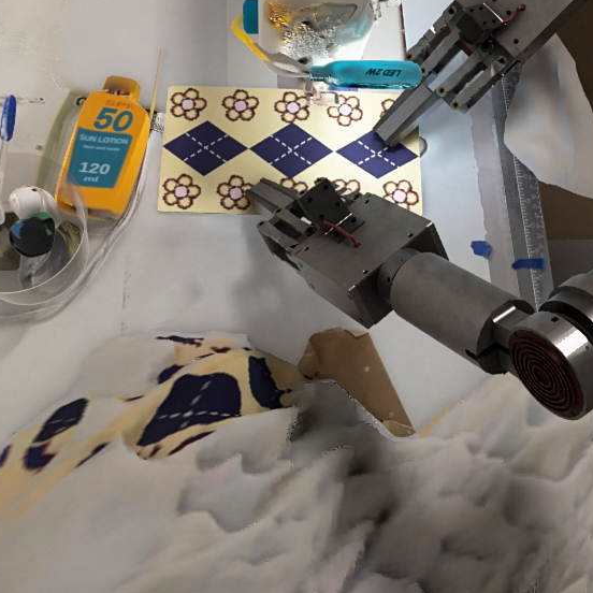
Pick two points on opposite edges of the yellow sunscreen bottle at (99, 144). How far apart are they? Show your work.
Physical size ≈ 6.6 cm
Edges: (72, 135), (142, 159)
Apparent size = √((142 - 72)² + (159 - 135)²) = 74 px
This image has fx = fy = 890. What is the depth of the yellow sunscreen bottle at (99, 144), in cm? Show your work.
Distance from the camera = focal length × physical size / apparent size = 890 × 6.6 / 74 = 79.4 cm
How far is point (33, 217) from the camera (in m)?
0.731
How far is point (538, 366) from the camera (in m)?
0.508
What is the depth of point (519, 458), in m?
0.698
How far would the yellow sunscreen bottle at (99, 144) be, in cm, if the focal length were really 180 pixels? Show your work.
Distance from the camera = focal length × physical size / apparent size = 180 × 6.6 / 74 = 16.1 cm
